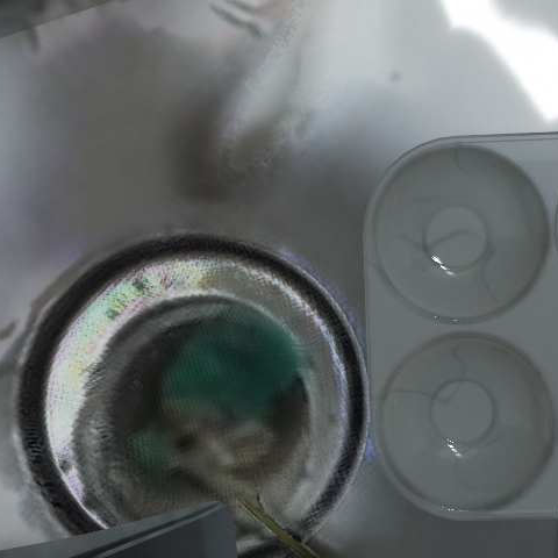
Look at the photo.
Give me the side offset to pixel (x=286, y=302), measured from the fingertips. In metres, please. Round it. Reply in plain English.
With respect to the gripper tips, the lateral displacement of pixel (x=286, y=302) is 0.03 m left.
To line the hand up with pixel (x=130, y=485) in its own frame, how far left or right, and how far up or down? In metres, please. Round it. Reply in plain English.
Aligning the claw with pixel (x=130, y=485) in the gripper frame takes 0.08 m left and 0.09 m down.
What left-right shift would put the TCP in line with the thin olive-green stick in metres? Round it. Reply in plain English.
Lining my fingers up with the thin olive-green stick takes a sideways move of 0.03 m left.
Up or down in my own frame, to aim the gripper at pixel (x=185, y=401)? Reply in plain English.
To aim directly at pixel (x=185, y=401), the end effector must shift, in its own frame, down.
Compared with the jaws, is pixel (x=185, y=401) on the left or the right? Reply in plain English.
Pixel (x=185, y=401) is positioned to the gripper's left.
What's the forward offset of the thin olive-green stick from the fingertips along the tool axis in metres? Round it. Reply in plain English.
In the gripper's forward direction, the gap from the tips to the thin olive-green stick measures 0.08 m.
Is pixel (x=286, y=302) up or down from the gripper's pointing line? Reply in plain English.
In the gripper frame, pointing straight at pixel (x=286, y=302) requires the gripper to move down.
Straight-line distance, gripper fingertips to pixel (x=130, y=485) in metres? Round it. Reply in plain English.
The distance separating pixel (x=130, y=485) from the fingertips is 0.15 m.
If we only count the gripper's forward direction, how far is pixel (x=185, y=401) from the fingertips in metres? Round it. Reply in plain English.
The forward distance from the fingertips along the approach axis to pixel (x=185, y=401) is 0.12 m.
